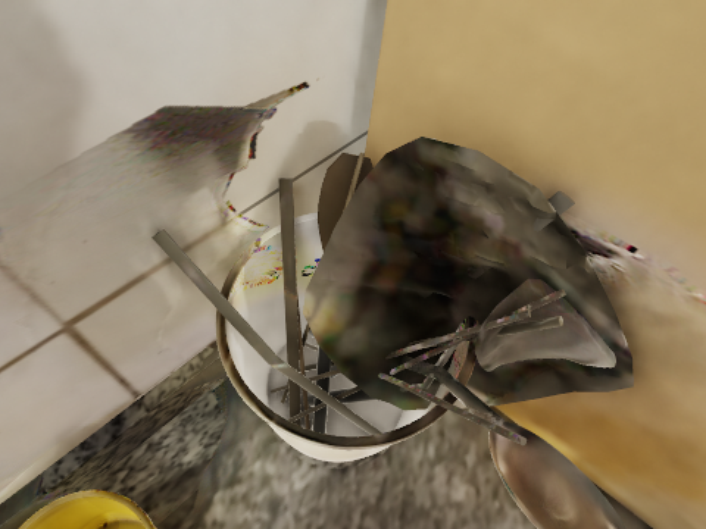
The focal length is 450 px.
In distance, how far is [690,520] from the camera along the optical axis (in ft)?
1.266

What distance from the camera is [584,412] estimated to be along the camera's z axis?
388 millimetres

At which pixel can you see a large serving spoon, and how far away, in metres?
(537, 494), 0.242 metres

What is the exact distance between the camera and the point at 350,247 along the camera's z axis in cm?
29.1

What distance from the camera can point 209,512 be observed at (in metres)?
0.399

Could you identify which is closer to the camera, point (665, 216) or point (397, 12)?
point (665, 216)

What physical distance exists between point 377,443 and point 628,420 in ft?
0.700

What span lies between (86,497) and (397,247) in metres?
0.300

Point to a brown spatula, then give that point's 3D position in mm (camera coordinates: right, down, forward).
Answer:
(333,185), at (-16, -62, 355)

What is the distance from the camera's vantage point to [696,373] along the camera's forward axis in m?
0.297

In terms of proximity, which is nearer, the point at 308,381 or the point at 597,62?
the point at 597,62

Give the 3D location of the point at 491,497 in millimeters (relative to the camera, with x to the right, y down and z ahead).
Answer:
(128, 217, 429)

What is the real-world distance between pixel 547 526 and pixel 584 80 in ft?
0.722

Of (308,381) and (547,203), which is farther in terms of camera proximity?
(308,381)

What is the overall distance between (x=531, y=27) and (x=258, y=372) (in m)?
0.349

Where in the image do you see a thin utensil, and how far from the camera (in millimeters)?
(169,244), 278 millimeters

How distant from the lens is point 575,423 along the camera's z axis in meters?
0.405

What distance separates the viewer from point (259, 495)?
41.0 cm

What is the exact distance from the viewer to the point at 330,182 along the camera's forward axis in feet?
1.164

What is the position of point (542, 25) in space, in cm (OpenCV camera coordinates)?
(9.3, -11.8, 23.0)
